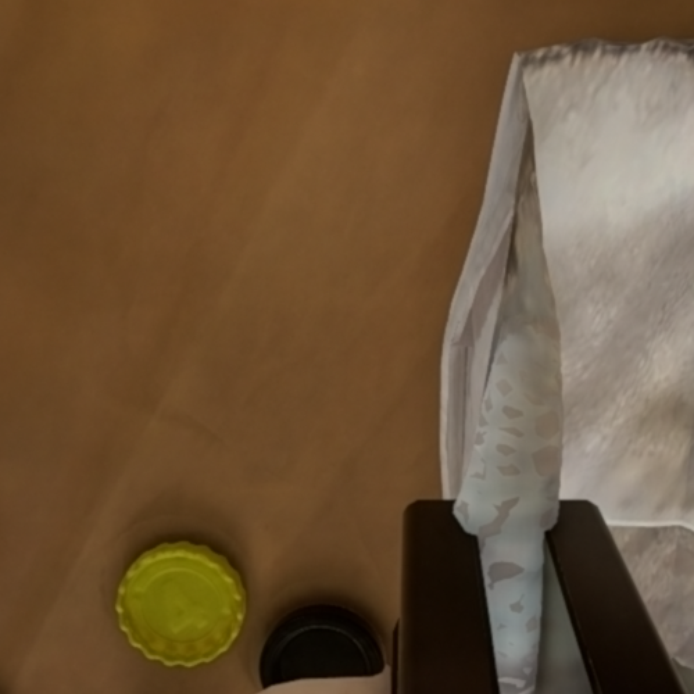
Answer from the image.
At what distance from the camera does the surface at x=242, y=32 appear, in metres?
Depth: 0.208 metres.
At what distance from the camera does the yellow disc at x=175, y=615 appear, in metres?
Depth: 0.237 metres.
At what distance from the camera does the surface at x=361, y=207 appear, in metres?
Depth: 0.214 metres.
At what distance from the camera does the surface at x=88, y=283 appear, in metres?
Depth: 0.224 metres.
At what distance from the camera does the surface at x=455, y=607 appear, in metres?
Depth: 0.071 metres.
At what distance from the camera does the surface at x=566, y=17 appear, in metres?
Depth: 0.201 metres.
